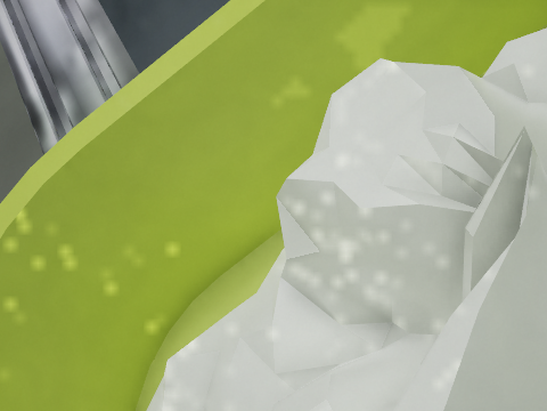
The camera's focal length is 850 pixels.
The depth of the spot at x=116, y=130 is 0.27 m.
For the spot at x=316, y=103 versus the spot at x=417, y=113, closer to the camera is the spot at x=417, y=113.
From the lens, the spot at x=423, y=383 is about 0.10 m away.
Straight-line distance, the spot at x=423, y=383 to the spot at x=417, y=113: 0.07 m.
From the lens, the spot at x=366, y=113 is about 0.17 m away.
